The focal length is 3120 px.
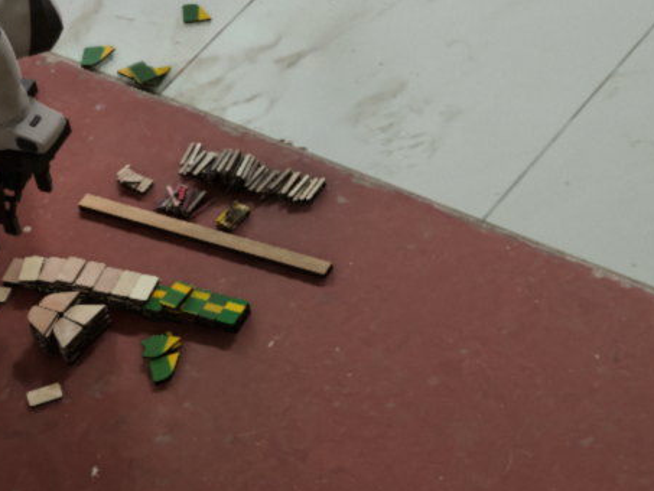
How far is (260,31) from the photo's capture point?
4871 mm

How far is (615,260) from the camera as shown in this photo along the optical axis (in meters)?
4.40

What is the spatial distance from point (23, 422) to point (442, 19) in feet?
3.18

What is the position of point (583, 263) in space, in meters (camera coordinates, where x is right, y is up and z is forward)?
(0.362, -0.025, 4.393)

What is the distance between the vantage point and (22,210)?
4.65 m

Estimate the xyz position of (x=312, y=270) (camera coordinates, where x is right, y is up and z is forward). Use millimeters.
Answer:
(-21, -36, 4451)

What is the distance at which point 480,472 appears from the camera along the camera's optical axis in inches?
163.38

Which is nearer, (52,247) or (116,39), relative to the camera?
(52,247)

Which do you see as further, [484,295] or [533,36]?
[533,36]

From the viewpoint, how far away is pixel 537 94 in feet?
15.32

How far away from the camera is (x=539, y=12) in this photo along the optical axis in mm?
4800

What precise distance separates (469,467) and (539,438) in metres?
0.10

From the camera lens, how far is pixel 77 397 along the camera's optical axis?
171.78 inches

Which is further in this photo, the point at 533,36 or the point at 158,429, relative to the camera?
the point at 533,36

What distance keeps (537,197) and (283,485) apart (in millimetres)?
626

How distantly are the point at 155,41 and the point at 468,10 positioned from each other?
49.4 centimetres

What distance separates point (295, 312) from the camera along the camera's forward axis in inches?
173.76
